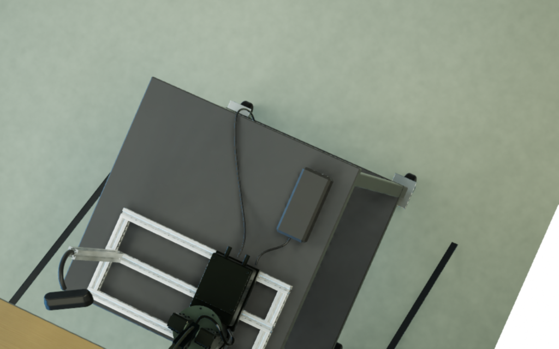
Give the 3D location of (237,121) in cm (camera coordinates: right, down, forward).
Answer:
(-8.5, -10.5, 452.0)

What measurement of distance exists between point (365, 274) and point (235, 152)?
2.117 feet

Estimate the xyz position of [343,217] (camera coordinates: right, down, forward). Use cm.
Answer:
(14.3, 9.7, 504.4)

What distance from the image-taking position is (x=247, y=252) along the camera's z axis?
4.500m

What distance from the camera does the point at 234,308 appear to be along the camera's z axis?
4407mm

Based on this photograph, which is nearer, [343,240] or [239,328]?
[239,328]

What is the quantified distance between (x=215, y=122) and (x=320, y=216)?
0.287 metres

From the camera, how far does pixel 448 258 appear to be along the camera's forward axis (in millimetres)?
5100

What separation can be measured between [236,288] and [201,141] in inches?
12.73

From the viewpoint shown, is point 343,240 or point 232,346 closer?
point 232,346

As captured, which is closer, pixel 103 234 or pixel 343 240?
pixel 103 234

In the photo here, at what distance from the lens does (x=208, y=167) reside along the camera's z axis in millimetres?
4529

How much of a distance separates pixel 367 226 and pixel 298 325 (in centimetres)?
27.1

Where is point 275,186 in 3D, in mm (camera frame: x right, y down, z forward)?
(-7, 24, 4495)

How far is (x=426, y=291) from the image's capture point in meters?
5.029

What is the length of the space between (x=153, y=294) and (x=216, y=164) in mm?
292

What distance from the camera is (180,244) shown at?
4514mm

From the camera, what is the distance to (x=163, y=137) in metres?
4.553

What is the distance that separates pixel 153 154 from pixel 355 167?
416 millimetres

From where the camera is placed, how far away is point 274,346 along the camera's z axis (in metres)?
4.477

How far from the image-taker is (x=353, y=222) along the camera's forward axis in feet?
16.531
